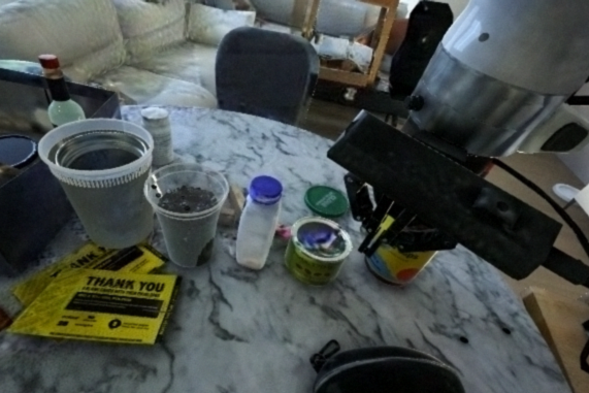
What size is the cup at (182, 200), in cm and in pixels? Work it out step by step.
True span ≈ 12.2 cm
Opposite edges: (167, 249), (194, 163)
Span in pixels = √((194 − 167)² + (249 − 163)²) = 90 px
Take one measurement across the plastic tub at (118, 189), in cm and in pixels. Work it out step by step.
True span ≈ 15.9 cm
Opposite edges: (95, 118), (95, 243)
Span in pixels = 243 − 118 = 125 px
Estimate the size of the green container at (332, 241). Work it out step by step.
True span ≈ 10.3 cm
Opposite edges: (298, 280), (331, 220)
Span in pixels = √((331 − 298)² + (280 − 220)²) = 68 px
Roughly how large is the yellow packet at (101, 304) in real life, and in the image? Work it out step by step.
True span ≈ 15.3 cm
Opposite edges: (34, 300), (172, 310)
Span in pixels = √((172 − 34)² + (310 − 300)²) = 138 px
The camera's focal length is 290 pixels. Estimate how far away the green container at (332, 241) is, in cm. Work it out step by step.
Distance from the camera = focal length × true span / span in pixels = 290 × 10.3 / 68 = 43.9 cm
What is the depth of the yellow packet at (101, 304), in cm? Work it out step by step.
Distance from the camera = focal length × true span / span in pixels = 290 × 15.3 / 138 = 32.2 cm
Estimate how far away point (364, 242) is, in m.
0.354
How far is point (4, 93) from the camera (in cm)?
52.7
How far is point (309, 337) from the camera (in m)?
0.371
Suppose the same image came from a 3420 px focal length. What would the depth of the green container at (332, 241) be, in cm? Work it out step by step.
Distance from the camera = focal length × true span / span in pixels = 3420 × 10.3 / 68 = 518.0 cm
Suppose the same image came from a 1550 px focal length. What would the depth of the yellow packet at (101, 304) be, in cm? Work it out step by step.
Distance from the camera = focal length × true span / span in pixels = 1550 × 15.3 / 138 = 171.8 cm
